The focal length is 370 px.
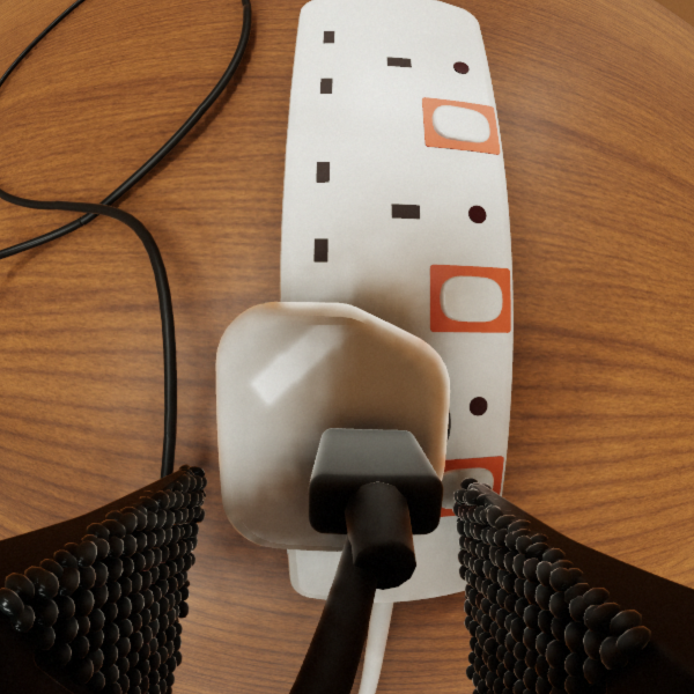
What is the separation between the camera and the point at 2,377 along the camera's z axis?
4.80 inches

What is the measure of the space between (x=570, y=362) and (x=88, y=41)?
0.914ft

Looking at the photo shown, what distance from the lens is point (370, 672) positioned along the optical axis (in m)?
0.117

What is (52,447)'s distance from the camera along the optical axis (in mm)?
123

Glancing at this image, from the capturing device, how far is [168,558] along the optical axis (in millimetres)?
64

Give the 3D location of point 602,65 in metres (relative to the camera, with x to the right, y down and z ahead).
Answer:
(0.128, -0.142, 0.117)

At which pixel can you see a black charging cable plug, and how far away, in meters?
(395,507), 0.035 meters

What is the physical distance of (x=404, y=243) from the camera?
0.305 ft

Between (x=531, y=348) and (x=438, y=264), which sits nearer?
(x=438, y=264)

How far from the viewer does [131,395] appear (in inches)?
4.83

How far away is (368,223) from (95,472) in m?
0.141

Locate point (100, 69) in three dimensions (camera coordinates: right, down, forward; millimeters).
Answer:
(-120, -133, 116)

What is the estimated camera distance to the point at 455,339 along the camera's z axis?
3.71 inches

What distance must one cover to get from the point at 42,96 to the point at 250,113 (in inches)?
5.13

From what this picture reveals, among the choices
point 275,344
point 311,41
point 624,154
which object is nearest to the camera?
point 275,344

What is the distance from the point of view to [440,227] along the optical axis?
9.3 cm

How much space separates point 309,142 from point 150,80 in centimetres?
9.9

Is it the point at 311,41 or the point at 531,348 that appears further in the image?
the point at 531,348
